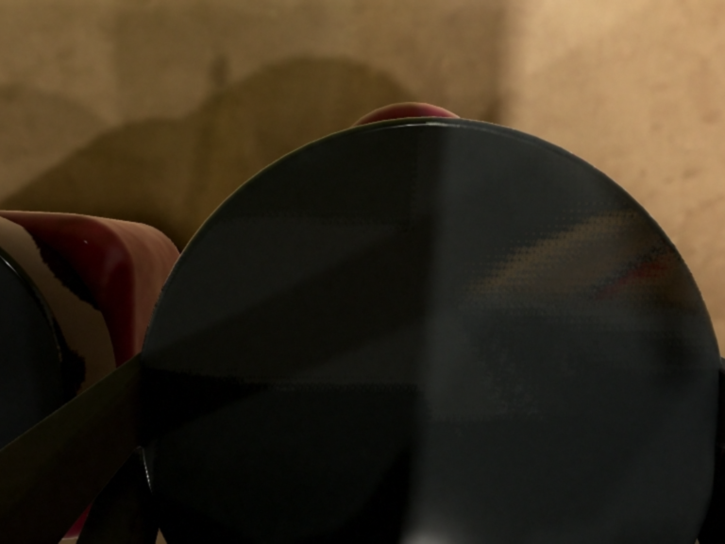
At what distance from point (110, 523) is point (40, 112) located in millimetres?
154

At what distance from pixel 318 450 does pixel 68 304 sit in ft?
0.240

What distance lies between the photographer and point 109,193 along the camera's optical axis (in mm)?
175

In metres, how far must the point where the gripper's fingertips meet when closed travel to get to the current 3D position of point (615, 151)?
0.127

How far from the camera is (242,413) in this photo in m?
0.074

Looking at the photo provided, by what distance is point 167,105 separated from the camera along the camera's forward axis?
0.570ft

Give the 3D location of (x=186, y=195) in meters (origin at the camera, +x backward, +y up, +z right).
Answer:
(-0.175, 0.025, -0.059)

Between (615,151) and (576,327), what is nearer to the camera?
(576,327)

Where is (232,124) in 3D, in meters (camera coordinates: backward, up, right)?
(-0.174, 0.049, -0.043)

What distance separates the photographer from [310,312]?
7.3 centimetres

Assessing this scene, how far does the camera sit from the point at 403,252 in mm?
73

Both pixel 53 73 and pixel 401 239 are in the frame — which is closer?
pixel 401 239

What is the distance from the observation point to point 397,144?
7.3cm

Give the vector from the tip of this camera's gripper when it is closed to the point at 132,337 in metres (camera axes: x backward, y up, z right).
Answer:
(-0.048, 0.000, -0.069)

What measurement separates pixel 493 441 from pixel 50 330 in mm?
89

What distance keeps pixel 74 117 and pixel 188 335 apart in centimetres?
13.8

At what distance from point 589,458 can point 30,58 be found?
0.655 ft

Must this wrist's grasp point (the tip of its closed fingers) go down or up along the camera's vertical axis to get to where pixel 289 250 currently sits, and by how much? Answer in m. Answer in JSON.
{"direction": "up", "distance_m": 0.020}

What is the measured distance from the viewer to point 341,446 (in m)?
0.074

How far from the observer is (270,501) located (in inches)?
2.91

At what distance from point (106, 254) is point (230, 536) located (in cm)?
8.3

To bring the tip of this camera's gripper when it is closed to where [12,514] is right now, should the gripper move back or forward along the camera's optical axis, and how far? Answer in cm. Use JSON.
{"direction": "back", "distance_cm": 3.9}

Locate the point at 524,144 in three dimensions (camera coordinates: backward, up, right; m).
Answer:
(-0.073, 0.018, 0.023)

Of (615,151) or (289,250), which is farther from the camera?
(615,151)

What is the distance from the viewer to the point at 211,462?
7.4cm
